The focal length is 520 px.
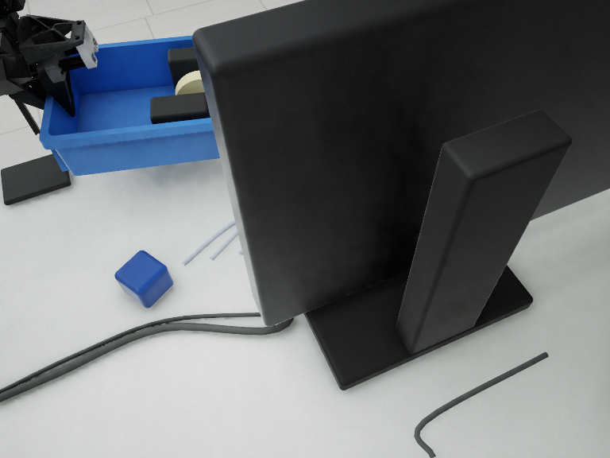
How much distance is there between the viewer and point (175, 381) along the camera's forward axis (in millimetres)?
554

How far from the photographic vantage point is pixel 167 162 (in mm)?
651

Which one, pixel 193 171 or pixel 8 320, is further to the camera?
pixel 193 171

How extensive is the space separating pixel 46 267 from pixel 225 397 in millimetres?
291

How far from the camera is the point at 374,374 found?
1.769ft

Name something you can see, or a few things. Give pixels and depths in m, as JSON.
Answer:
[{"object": "black rectangular slab", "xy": [36, 184], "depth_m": 0.716}, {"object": "blue cube", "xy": [141, 270], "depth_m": 0.588}, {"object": "cable", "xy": [229, 330], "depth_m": 0.577}]

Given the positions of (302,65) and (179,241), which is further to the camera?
(179,241)

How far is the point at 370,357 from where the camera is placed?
1.771ft

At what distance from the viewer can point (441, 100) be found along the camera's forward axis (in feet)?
1.20

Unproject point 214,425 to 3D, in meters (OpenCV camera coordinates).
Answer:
(-0.092, 0.200, 0.526)

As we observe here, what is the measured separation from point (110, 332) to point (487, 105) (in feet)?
1.52

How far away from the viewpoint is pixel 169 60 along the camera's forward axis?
26.24 inches

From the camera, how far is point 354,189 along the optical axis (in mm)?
406

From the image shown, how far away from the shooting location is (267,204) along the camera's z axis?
376 mm

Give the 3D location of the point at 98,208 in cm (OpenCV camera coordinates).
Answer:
(-28.0, -2.7, 69.8)

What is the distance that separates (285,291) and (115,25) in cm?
212.4

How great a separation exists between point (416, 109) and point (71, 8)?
95.48 inches
